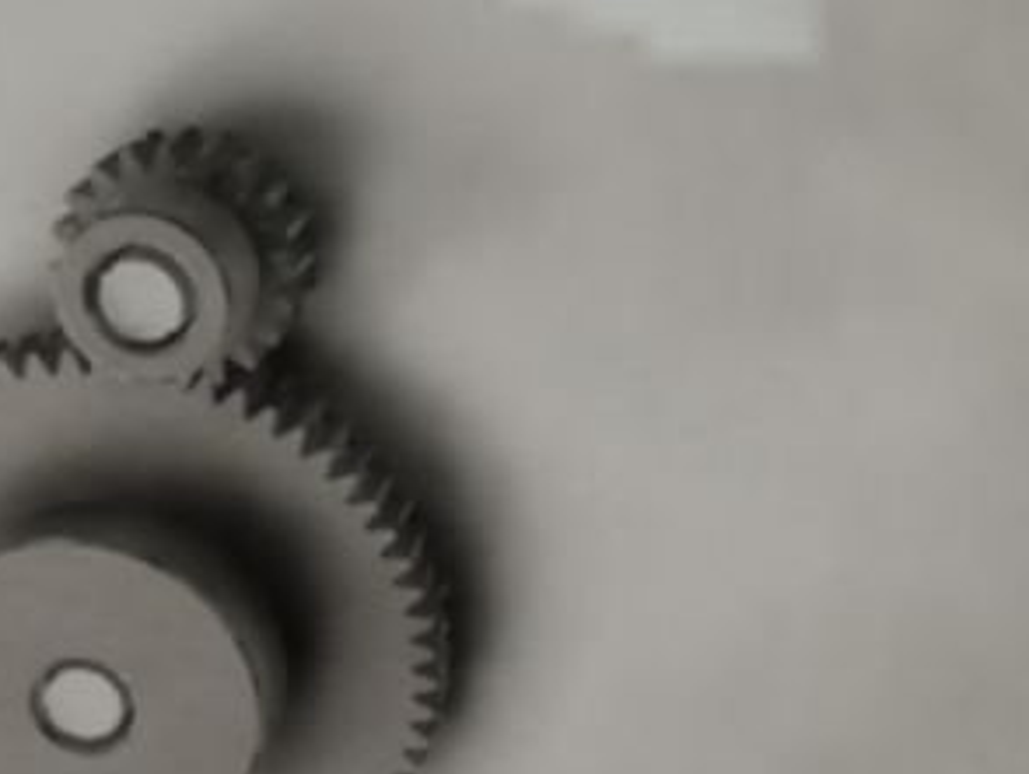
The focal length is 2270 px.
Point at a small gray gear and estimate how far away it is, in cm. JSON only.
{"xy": [201, 218], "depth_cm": 19.6}
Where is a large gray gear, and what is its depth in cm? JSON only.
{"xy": [253, 555], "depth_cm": 21.6}
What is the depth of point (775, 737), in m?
0.235
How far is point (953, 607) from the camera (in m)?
0.229
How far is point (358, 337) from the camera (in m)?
0.218
